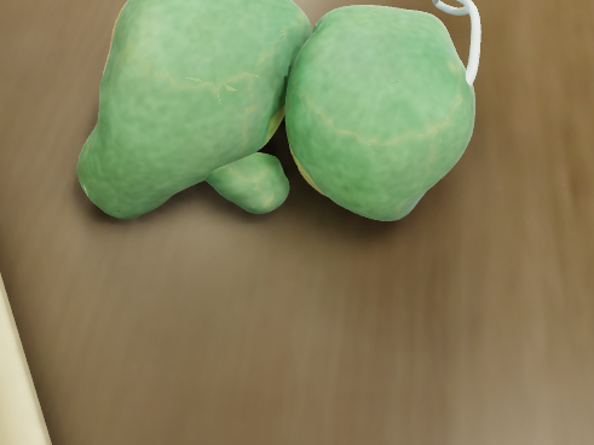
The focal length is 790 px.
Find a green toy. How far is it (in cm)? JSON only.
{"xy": [394, 136], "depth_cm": 11.9}
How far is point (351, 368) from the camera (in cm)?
12.3
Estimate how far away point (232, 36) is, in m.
0.126
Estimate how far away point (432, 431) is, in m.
0.117
